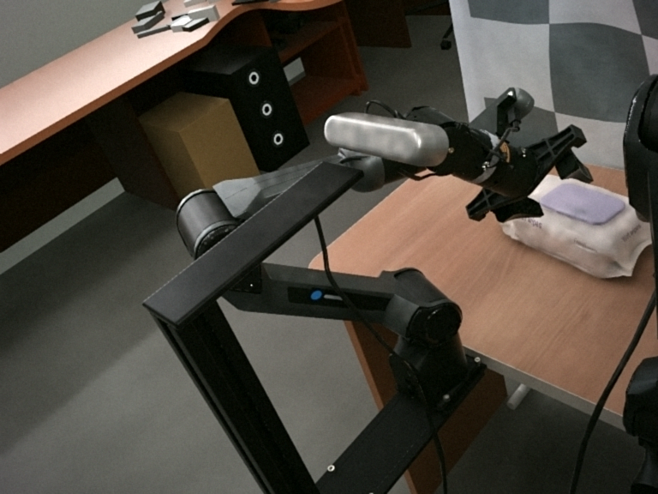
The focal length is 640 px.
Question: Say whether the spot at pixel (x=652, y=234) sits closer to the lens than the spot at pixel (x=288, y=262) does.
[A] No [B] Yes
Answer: B

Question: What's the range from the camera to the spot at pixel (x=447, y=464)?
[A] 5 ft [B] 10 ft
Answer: A

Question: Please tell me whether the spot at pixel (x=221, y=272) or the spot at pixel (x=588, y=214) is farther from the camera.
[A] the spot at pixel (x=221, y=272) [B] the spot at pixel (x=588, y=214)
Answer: B

